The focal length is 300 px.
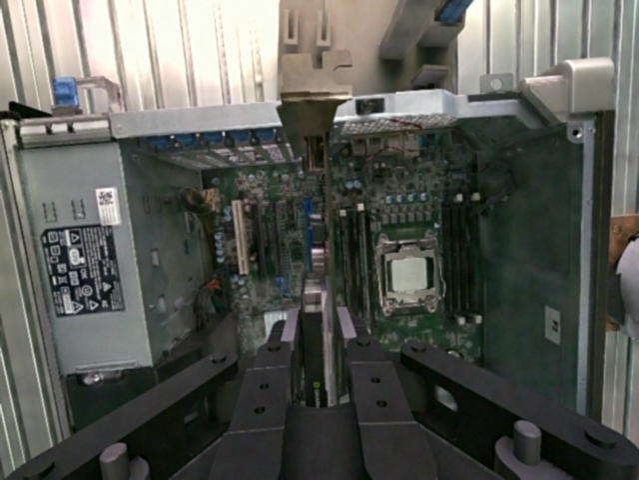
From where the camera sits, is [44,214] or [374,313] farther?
[374,313]

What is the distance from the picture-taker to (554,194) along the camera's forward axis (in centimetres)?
25.4

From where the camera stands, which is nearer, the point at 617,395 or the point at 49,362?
the point at 49,362

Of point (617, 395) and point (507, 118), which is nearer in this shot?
point (507, 118)

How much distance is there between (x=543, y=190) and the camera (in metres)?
0.266

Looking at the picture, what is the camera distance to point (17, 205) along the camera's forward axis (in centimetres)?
20.4

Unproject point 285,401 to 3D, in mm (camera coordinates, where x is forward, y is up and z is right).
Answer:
(72, -39, -8)

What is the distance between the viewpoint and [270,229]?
1.181ft

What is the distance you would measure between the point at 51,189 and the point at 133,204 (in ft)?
0.171

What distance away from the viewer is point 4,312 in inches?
15.24

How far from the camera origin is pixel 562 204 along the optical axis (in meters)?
0.248

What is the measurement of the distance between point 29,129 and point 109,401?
0.198 metres

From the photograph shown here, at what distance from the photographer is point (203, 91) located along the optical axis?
14.27 inches

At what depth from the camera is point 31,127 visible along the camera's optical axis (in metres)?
0.200

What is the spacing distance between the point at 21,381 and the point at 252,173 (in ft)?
1.357

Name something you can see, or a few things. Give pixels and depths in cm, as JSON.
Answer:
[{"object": "gpu", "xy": [312, 116], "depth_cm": 9.8}, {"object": "silver cpu", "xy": [405, 273], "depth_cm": 36.4}, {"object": "ram stick", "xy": [348, 285], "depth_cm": 33.8}]

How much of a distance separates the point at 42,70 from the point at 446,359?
0.505 m

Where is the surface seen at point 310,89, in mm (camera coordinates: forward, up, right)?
(82, 41, -3)
